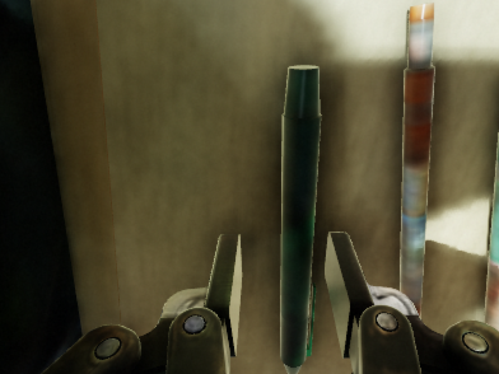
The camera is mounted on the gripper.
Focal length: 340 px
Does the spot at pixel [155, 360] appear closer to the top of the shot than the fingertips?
no
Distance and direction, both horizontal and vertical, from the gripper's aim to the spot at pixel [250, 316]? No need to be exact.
0.02 m to the left, 0.04 m down
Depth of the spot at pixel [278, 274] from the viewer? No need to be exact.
~0.14 m
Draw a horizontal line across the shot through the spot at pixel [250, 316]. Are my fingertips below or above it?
above
